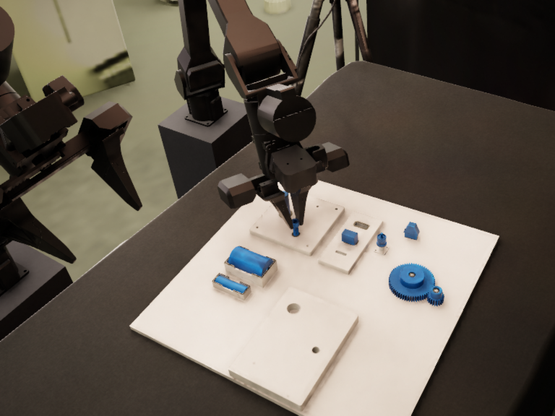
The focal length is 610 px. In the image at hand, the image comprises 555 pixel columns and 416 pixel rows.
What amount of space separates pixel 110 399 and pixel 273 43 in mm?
498

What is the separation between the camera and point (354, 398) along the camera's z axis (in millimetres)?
727

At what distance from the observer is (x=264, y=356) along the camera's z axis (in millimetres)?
767

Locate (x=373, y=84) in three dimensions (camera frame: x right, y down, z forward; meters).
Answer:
(0.195, -0.252, 1.255)

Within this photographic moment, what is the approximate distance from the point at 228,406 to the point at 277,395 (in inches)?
2.48

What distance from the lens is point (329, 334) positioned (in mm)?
782

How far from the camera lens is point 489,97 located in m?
1.178

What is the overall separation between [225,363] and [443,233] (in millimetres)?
375

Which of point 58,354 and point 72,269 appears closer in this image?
point 58,354

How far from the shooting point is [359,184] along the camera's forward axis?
1.026 m

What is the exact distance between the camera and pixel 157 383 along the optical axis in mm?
777

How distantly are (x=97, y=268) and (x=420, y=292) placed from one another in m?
0.482

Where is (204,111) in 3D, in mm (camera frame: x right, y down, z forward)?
(-142, -187, 1194)

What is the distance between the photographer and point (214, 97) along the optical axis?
3.896 ft

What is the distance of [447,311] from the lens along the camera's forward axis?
0.806 m

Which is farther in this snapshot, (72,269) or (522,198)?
(72,269)

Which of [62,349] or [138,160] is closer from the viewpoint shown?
[62,349]
